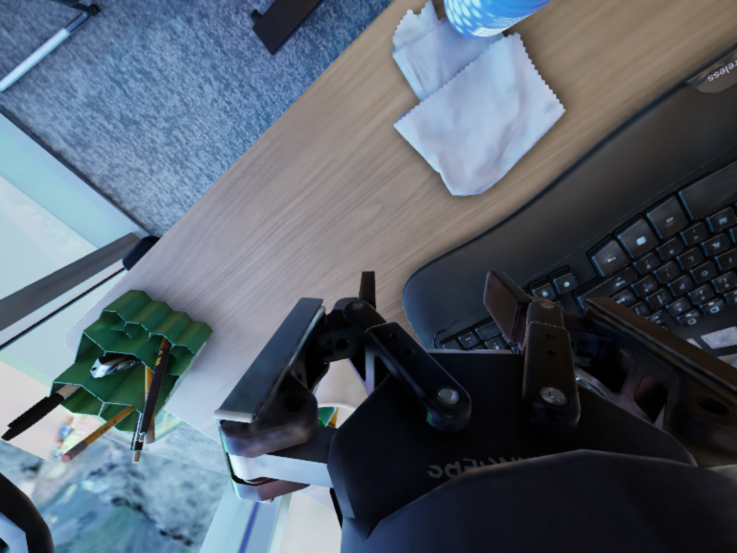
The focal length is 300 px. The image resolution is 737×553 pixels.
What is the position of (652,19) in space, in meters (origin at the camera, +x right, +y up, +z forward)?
(0.201, 0.182, 0.211)

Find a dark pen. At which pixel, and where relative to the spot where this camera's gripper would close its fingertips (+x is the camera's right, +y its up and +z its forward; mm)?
[155, 394], offset (-253, -118, 135)

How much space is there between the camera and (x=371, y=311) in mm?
117

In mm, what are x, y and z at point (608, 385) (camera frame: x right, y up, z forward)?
(89, -40, 110)

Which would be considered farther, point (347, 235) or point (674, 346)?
point (347, 235)

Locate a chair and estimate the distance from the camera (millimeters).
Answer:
[85, 12], 779 millimeters

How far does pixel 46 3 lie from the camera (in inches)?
31.55

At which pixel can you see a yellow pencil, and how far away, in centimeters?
(124, 412), 31.0 centimeters

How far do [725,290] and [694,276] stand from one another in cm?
3.1

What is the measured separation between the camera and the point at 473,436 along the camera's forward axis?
0.228ft

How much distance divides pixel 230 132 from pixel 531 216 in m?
0.979

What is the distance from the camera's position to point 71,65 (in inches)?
34.29

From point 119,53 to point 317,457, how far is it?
1.249m

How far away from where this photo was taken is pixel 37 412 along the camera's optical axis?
0.990 feet

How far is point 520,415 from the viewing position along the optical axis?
75 mm

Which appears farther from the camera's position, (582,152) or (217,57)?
(217,57)

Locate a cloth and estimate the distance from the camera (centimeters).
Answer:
(509, 106), 23.4 centimeters

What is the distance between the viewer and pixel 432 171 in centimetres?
26.9

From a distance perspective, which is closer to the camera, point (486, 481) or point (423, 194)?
point (486, 481)

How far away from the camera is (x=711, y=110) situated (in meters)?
0.215

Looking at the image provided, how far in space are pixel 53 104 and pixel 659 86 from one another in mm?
1443
